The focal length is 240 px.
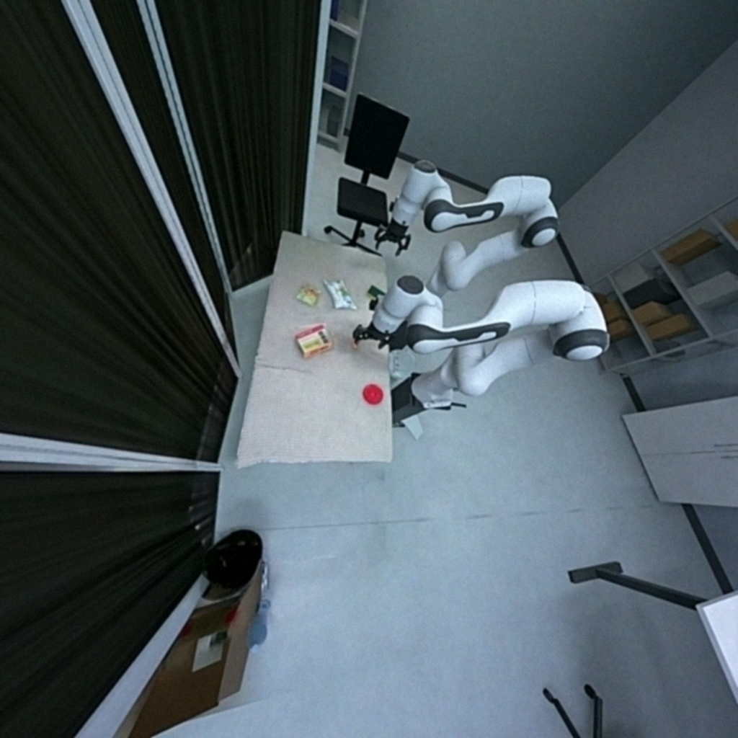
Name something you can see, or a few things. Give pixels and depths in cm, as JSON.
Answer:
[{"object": "water bottle", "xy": [254, 643], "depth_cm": 99.3}, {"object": "carton", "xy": [188, 675], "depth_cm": 102.1}, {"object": "office chair", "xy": [370, 130], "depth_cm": 184.0}]

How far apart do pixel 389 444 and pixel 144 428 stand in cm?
81.9

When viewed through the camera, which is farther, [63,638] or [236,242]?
[236,242]

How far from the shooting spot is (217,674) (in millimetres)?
1048

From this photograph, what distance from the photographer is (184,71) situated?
83.5 cm

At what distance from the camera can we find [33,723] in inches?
13.47

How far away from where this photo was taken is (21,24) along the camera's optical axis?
0.917 feet

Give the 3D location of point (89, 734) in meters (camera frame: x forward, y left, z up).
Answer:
(0.423, 0.500, -0.652)

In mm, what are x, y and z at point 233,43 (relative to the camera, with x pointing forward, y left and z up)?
(867, 495, 1192)

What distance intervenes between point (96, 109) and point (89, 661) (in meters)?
0.97

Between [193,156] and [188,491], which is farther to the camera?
[193,156]

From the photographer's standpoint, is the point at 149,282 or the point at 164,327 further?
the point at 164,327

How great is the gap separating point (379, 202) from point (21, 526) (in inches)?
99.73

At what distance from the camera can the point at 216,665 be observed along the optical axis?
1.06 metres

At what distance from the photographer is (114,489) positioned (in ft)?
1.67

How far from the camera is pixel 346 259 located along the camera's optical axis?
54.31 inches

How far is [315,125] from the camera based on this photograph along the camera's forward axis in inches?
50.53

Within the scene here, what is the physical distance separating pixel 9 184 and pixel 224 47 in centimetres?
110.3
